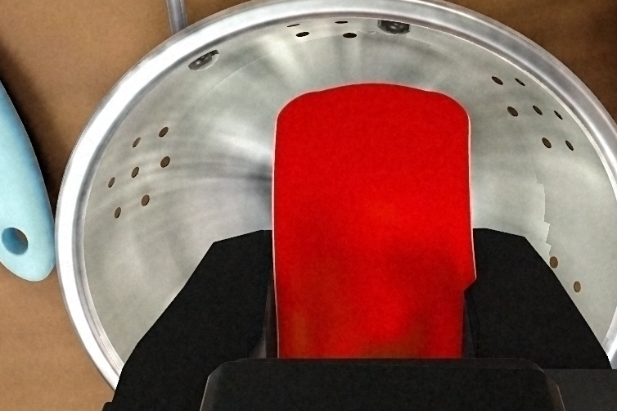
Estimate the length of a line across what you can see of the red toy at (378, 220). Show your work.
Real size ≈ 2.7 cm
Edge pixels: (271, 220), (471, 220)
Size in pixels = 471 − 271 = 200 px
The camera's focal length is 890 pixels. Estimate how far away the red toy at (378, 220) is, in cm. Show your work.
Depth = focal length × real size ÷ size in pixels = 890 × 2.7 ÷ 200 = 12.0 cm
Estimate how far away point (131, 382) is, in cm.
9.9
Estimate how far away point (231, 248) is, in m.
0.130
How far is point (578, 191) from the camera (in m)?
0.155
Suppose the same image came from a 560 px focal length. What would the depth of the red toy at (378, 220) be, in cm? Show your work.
Depth = focal length × real size ÷ size in pixels = 560 × 2.7 ÷ 200 = 7.6 cm
